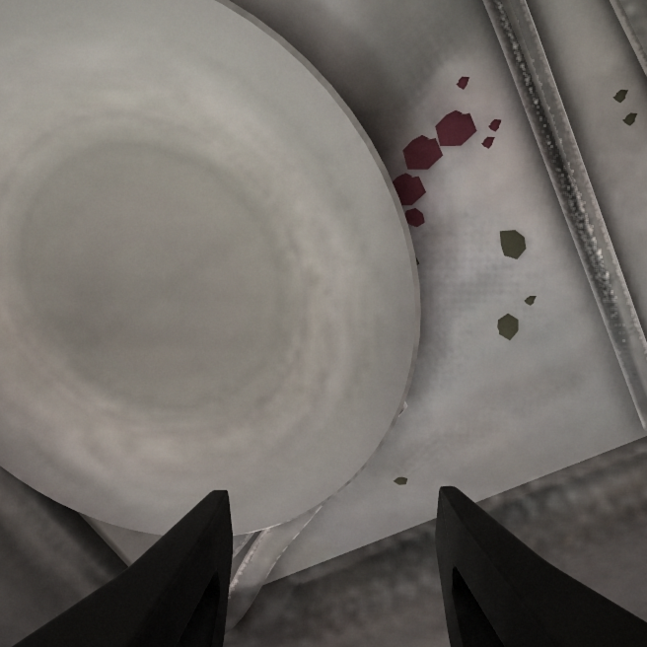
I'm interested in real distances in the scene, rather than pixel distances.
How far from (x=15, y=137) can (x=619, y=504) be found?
27.8 cm

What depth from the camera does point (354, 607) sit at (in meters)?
0.287

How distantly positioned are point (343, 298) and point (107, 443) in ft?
0.450

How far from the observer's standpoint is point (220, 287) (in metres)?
0.240

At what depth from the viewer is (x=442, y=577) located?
0.355ft

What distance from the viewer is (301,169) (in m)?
0.196

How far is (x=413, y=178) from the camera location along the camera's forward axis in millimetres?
211

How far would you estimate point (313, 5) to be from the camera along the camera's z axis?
19.8cm

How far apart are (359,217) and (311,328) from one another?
55 mm

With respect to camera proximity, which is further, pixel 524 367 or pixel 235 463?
pixel 235 463

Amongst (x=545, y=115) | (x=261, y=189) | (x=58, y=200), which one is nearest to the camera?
(x=545, y=115)

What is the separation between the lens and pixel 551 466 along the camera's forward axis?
245mm

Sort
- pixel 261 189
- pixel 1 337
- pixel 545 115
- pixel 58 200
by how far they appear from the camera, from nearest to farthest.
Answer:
pixel 545 115 → pixel 261 189 → pixel 58 200 → pixel 1 337

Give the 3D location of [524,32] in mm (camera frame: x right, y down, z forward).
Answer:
(61, -88, 179)

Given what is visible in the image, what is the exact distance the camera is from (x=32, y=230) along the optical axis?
9.79 inches

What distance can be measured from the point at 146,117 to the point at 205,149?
0.024 meters

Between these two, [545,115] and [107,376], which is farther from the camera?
[107,376]

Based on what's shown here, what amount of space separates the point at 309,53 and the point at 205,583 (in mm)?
175

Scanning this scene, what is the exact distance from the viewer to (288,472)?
9.63 inches

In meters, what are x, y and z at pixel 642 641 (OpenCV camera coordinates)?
(0.033, 0.032, 0.059)

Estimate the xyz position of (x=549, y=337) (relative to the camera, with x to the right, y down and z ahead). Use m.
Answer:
(0.087, 0.006, 0.224)
